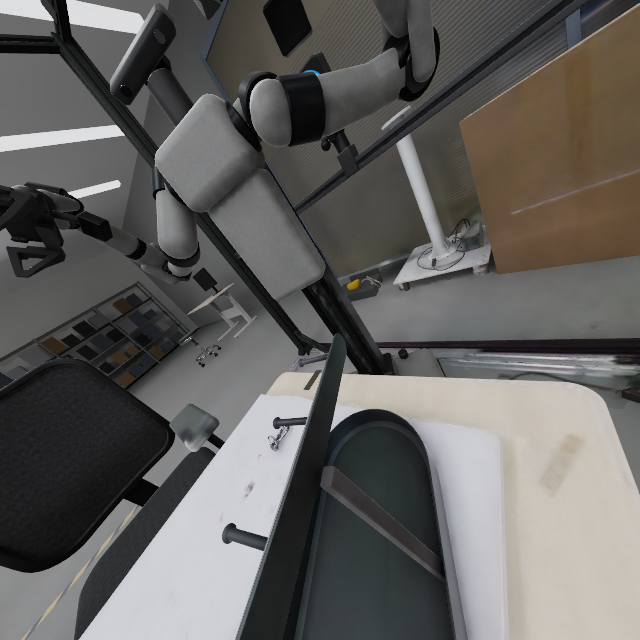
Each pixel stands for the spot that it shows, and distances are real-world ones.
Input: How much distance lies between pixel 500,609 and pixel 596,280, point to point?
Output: approx. 57.8 inches
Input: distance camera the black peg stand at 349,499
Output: approx. 5.0 inches
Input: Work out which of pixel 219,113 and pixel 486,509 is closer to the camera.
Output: pixel 486,509
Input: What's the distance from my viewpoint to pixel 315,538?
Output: approx. 10.2 inches
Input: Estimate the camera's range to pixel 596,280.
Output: approx. 39.7 inches
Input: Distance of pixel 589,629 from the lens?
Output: approx. 5.9 inches
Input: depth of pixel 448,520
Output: approx. 8.4 inches
